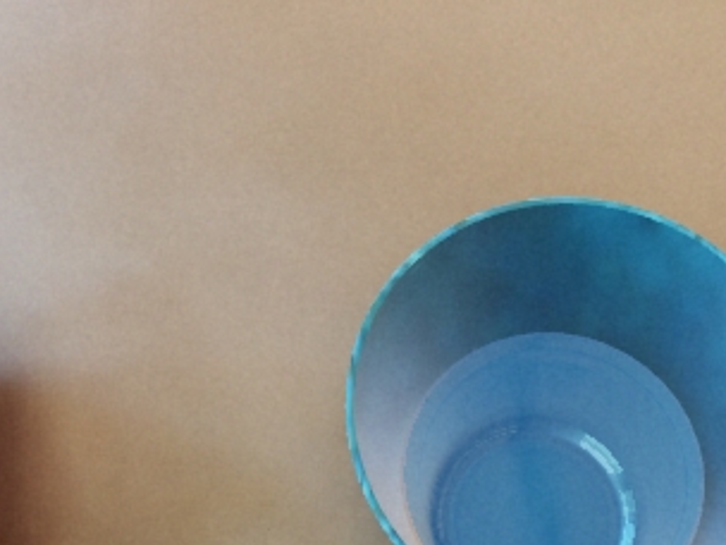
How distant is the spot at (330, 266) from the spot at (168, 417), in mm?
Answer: 66 mm
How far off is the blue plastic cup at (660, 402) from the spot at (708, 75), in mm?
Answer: 165 mm
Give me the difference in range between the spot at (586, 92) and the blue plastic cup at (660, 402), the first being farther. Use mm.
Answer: 108 mm
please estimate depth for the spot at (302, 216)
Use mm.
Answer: 248 mm
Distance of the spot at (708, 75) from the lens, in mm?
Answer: 270 mm
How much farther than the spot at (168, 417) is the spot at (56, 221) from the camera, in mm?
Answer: 43 mm
